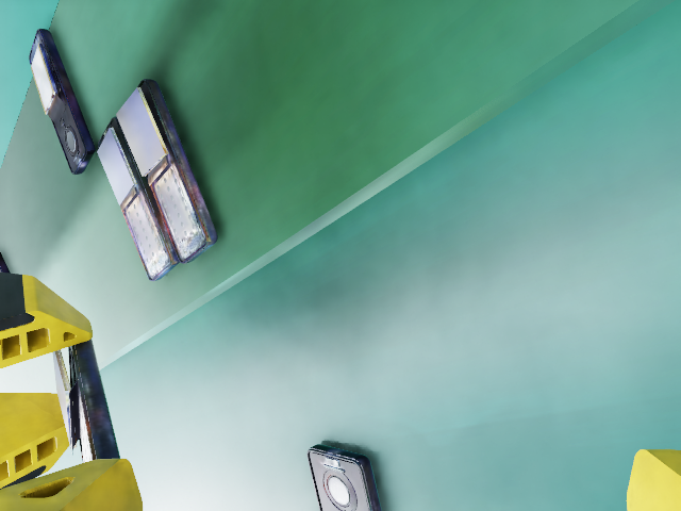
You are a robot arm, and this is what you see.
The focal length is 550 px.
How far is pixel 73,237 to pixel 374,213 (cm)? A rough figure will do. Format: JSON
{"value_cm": 40}

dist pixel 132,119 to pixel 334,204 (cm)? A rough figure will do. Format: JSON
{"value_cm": 18}

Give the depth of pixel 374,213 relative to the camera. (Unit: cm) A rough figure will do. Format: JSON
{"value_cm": 26}

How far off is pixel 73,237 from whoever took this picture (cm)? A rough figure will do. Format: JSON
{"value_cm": 54}

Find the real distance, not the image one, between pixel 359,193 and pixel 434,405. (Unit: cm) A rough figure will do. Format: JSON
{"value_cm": 11}

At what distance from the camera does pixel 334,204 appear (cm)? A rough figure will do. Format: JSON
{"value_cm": 27}

